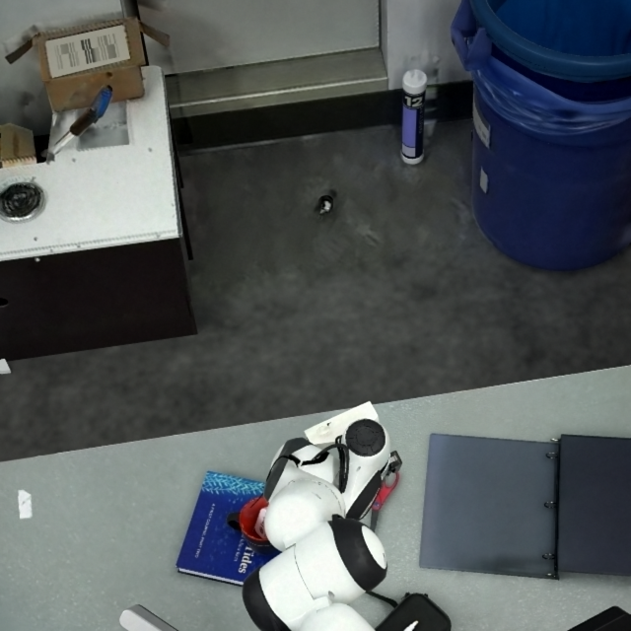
How far away from the viewer does the dark blue folder at pixel column 466, row 495 sit, in feet?

9.6 ft.

How far off is the spot at pixel column 364, row 45 from whoever took this picture, in feet?

14.2 ft.

What is the distance between the camera and the small carton at pixel column 74, row 50, in feet?

12.7 ft.

